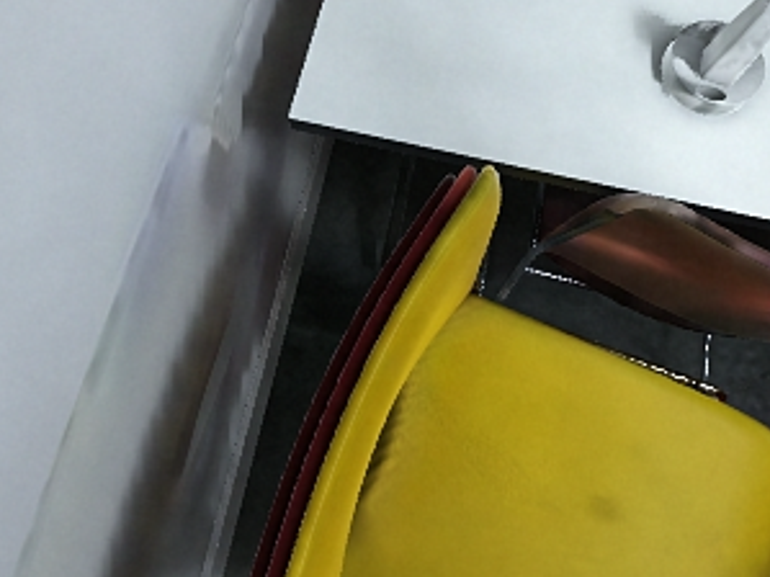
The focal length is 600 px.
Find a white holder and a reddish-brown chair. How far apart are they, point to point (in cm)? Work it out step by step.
White holder: pixel (727, 60), depth: about 55.8 cm
Reddish-brown chair: pixel (665, 240), depth: about 59.4 cm
Offset across the image: about 17.1 cm
Depth offset = 59.4 - 55.8 = 3.6 cm
Straight-line distance = sqrt(offset across the image^2 + depth offset^2) = sqrt(17.1^2 + 3.6^2) = 17.5 cm
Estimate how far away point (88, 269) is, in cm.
42.6
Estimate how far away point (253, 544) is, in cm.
113.4
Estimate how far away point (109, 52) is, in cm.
39.4
